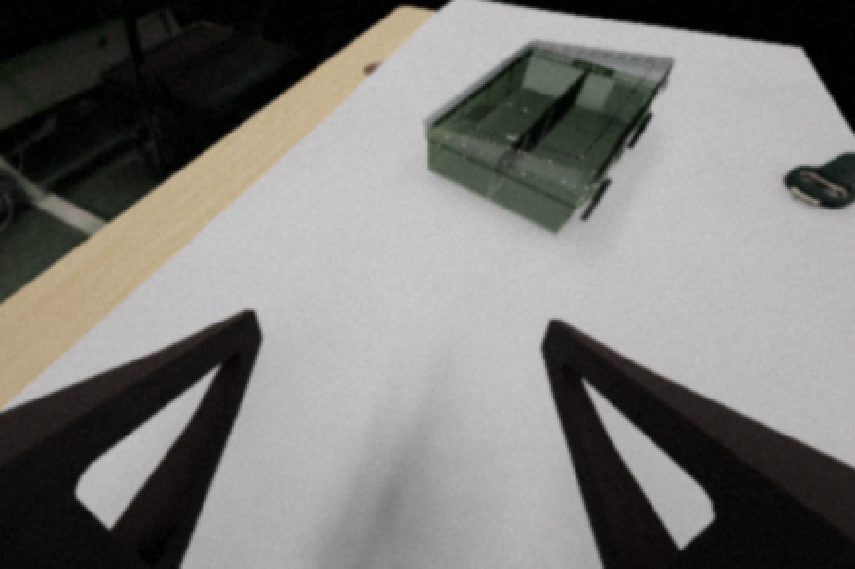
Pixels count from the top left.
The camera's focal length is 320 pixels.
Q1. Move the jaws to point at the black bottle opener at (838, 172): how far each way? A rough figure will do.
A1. 14 in to the right and 0 in up.

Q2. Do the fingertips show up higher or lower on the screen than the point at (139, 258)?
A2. Lower.

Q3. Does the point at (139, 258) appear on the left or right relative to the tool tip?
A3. Left.

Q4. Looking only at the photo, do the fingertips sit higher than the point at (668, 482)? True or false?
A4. True.

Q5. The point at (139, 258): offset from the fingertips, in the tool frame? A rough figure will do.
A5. 8 in to the left, 2 in down and 5 in forward.

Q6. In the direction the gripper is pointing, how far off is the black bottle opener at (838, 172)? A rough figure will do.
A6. About 8 in.

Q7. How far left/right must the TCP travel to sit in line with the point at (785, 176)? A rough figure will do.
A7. 13 in to the right.

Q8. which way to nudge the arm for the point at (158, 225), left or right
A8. Left.

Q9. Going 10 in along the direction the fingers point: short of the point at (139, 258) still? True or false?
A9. False.

